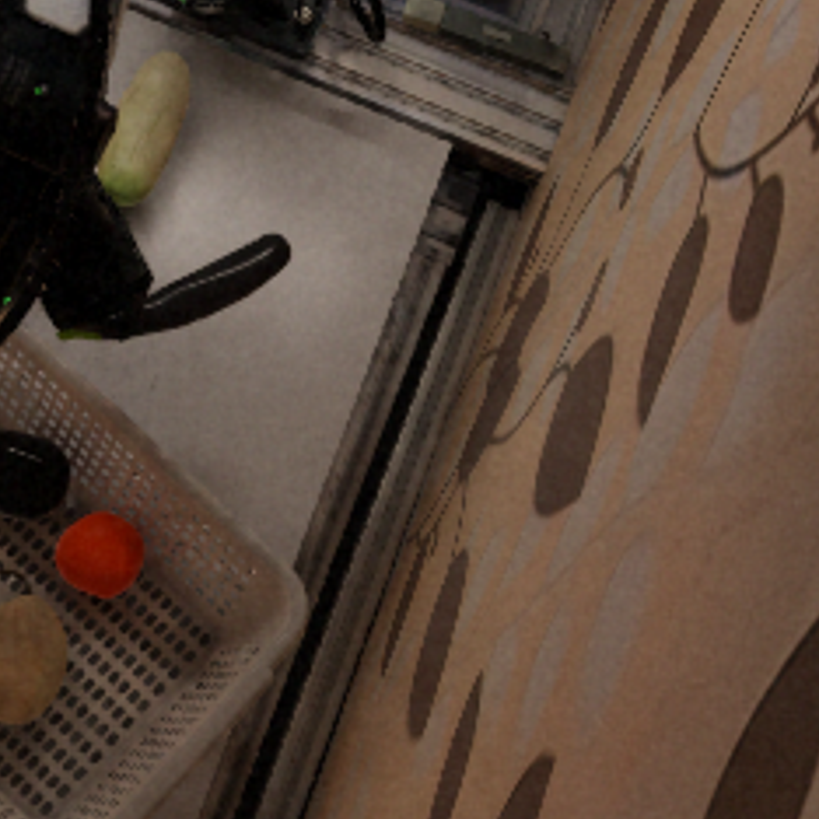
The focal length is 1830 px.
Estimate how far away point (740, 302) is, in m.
0.679
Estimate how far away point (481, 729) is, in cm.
83.2
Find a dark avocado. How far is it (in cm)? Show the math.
Location: (15, 477)
Edges: (7, 517), (28, 434)
Size in pixels = sqrt((28 - 7)^2 + (517 - 434)^2) = 86 px
Physical size ≈ 5.9 cm
Depth = focal length * physical size / size in pixels = 1830 * 5.9 / 86 = 125.5 cm
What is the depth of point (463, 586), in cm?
103.6
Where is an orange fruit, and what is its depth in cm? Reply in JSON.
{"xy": [82, 558], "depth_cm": 125.3}
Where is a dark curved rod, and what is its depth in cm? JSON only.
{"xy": [229, 281], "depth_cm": 120.7}
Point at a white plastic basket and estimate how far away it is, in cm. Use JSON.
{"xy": [267, 607], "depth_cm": 123.8}
